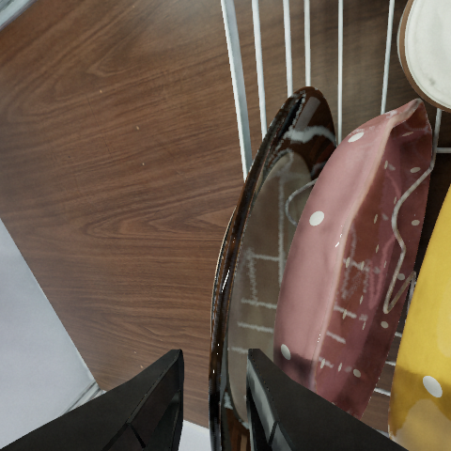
Aligning the claw with the white wire dish rack near <246, 163> in the gripper's own frame takes 0.6 inches right and 2.8 inches up.
The separation between the fingertips and point <194, 74> measures 10.5 inches.
The Euclidean distance from the gripper fingertips to point <296, 31> is 9.6 inches.
Seen from the camera, point <221, 212> lies at a depth of 14.4 inches.
Seen from the camera, the white wire dish rack near <246, 163> lies at a depth of 7.4 inches.
